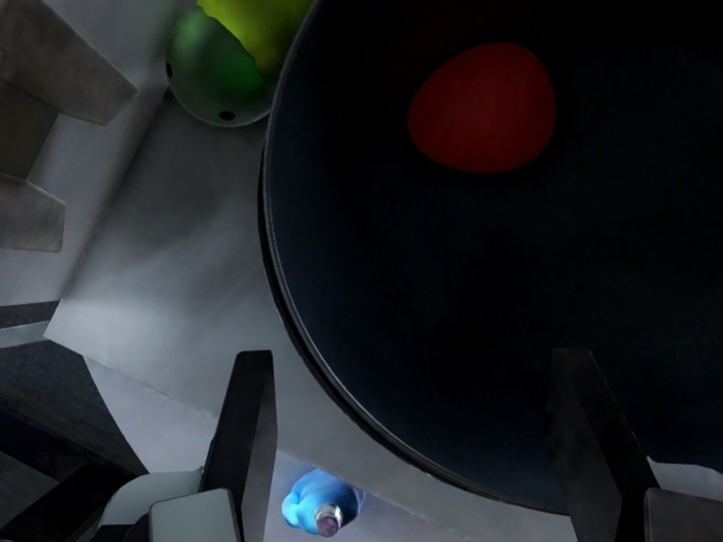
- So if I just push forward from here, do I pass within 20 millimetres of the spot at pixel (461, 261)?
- no
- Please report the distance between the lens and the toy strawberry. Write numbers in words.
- two hundred seven millimetres
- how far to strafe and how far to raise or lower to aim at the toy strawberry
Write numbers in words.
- right thirty-four millimetres and up twenty-five millimetres
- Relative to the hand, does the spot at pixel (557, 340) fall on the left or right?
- right
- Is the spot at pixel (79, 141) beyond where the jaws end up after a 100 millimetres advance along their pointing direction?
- no
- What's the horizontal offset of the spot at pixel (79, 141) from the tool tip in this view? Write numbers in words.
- left eighty-seven millimetres
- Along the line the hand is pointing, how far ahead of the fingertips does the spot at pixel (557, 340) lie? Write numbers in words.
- eighty-seven millimetres
